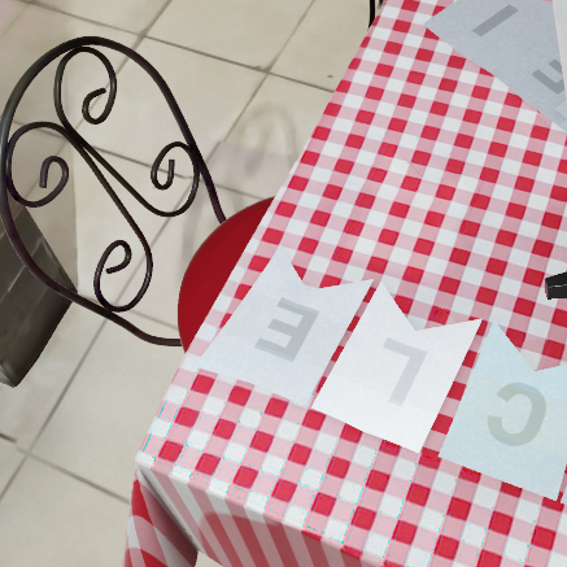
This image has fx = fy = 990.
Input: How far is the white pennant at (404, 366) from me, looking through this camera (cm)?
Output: The camera is 97.9 centimeters from the white pennant at (404, 366).
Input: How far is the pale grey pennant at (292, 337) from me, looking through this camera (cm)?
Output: The camera is 101.3 centimeters from the pale grey pennant at (292, 337).
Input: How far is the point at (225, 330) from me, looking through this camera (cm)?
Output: The camera is 102.9 centimeters from the point at (225, 330).
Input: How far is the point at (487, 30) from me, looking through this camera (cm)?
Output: The camera is 119.4 centimeters from the point at (487, 30).
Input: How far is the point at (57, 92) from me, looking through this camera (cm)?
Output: The camera is 123.6 centimeters from the point at (57, 92).
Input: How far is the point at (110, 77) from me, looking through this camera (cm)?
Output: The camera is 131.0 centimeters from the point at (110, 77).
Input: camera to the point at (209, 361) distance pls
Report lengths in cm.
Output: Looks like 101.3 centimeters.
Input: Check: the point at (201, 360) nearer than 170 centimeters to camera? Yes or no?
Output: yes
